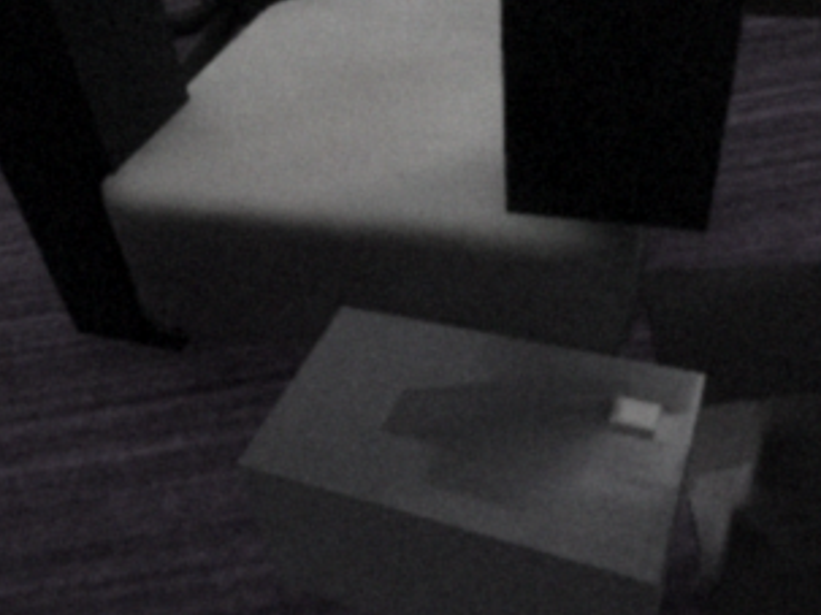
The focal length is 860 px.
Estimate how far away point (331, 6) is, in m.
1.002
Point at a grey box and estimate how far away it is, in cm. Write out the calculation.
Pixel: (521, 453)
Opposite edges: (249, 446), (674, 541)
Size in the image = sqrt((674 - 249)^2 + (541 - 446)^2) = 435 px
Real size: about 28.2 cm
Depth = focal length * real size / size in the image = 860 * 28.2 / 435 = 55.8 cm
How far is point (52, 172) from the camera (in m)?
0.813
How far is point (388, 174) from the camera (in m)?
0.708
